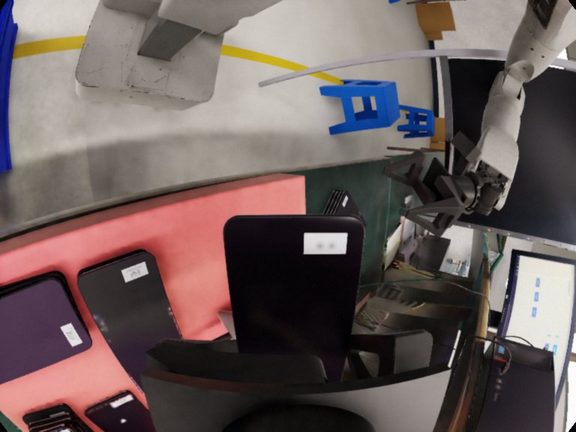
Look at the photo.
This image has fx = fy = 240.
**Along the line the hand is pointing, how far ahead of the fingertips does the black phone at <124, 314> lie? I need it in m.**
The black phone at <124, 314>: 0.016 meters.

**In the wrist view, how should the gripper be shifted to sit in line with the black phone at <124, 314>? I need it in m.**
It needs 0.149 meters left and 0.006 meters up.

